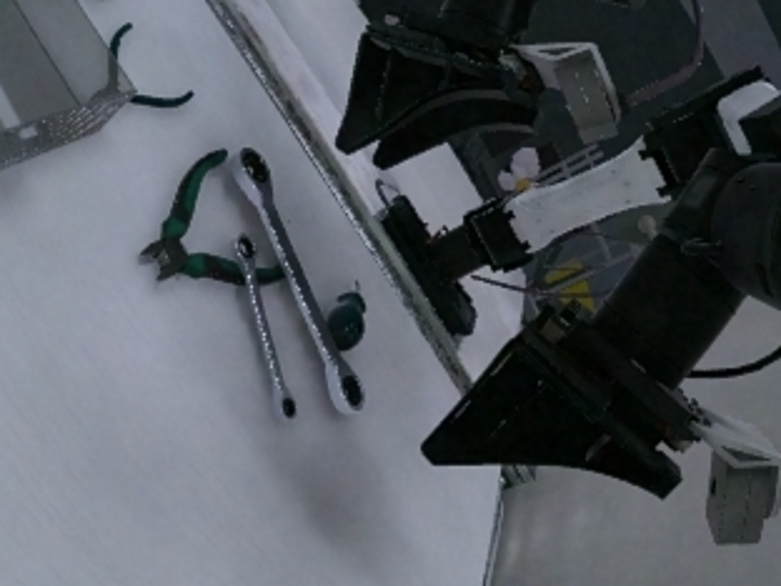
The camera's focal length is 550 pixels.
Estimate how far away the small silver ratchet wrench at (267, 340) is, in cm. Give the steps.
Actual size ≈ 13.9 cm
Endpoints: (239, 235), (289, 420)
Size in the image = sqrt((289 - 239)^2 + (420 - 235)^2) = 192 px
Depth = focal length * actual size / size in the image = 550 * 13.9 / 192 = 39.8 cm
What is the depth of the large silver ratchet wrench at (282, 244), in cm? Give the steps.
Actual size ≈ 23.1 cm
Endpoints: (241, 150), (355, 410)
Size in the image = sqrt((355 - 241)^2 + (410 - 150)^2) = 284 px
Depth = focal length * actual size / size in the image = 550 * 23.1 / 284 = 44.7 cm
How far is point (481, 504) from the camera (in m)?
0.584
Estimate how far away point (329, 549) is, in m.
0.363
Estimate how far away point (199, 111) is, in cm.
47.3
